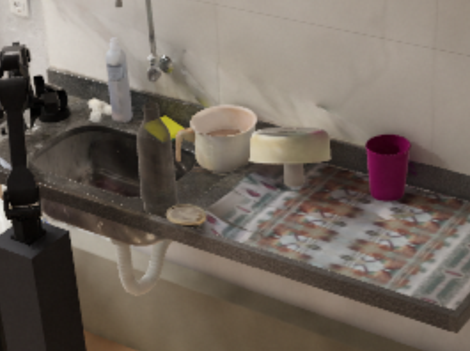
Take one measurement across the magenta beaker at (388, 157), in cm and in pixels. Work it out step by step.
Physical size: about 16.0 cm
Edges: (388, 134), (388, 201)
Apparent size = 201 - 134 = 67 px
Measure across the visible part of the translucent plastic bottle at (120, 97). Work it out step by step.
Physical size: about 20.3 cm
Edges: (115, 51), (123, 122)
Apparent size = sqrt((123 - 115)^2 + (122 - 51)^2) = 71 px
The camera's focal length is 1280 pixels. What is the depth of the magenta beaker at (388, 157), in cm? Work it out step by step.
Depth = focal length * physical size / apparent size = 1280 * 16.0 / 67 = 305.7 cm
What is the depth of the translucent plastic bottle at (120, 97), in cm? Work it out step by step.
Depth = focal length * physical size / apparent size = 1280 * 20.3 / 71 = 366.0 cm
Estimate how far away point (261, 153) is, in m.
3.092
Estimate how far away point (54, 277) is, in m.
3.093
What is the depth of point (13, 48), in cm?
328.6
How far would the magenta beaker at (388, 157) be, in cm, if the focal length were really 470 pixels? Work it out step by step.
Depth = focal length * physical size / apparent size = 470 * 16.0 / 67 = 112.2 cm
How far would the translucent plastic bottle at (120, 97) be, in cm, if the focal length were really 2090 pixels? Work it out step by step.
Depth = focal length * physical size / apparent size = 2090 * 20.3 / 71 = 597.6 cm
